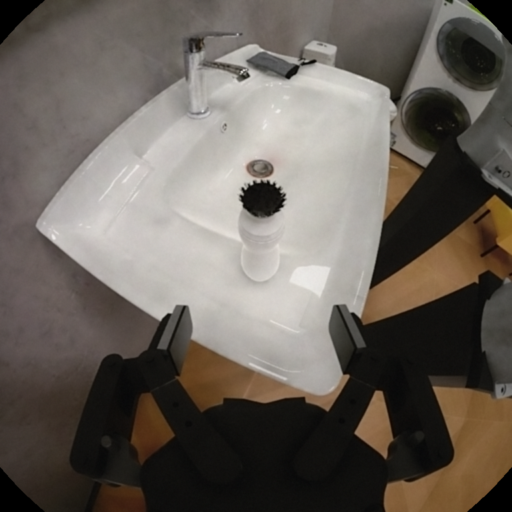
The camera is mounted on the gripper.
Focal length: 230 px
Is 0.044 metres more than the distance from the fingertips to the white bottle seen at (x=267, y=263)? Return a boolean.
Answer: false
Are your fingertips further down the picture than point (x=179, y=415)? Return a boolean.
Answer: False.
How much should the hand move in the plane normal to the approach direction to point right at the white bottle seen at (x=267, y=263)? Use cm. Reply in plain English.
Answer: To center the white bottle seen at (x=267, y=263) on the tool axis, the gripper moves 0.8 centimetres right and 1.8 centimetres down.
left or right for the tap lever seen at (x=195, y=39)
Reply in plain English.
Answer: Measured against the claw, the tap lever seen at (x=195, y=39) lies left.
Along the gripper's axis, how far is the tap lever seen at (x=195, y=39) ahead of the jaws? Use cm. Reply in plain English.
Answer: Measured along the approach axis, the fingertips are short of the tap lever seen at (x=195, y=39) by 29.4 centimetres.
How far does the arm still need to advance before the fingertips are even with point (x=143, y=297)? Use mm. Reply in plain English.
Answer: Looking down the gripper's axis, the fingertips are behind point (x=143, y=297) by 80 millimetres.
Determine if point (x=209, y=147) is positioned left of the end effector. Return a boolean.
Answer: true
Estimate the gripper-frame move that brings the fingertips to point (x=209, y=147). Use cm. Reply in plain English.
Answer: Measured from the fingertips in gripper coordinates, point (x=209, y=147) lies 10.1 centimetres left, 10.4 centimetres up and 38.7 centimetres forward.
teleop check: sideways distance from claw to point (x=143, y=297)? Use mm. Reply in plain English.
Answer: Taken left-right from the claw, point (x=143, y=297) is located 130 millimetres left.
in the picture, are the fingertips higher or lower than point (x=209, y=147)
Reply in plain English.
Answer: In the picture, the fingertips appear lower than point (x=209, y=147).
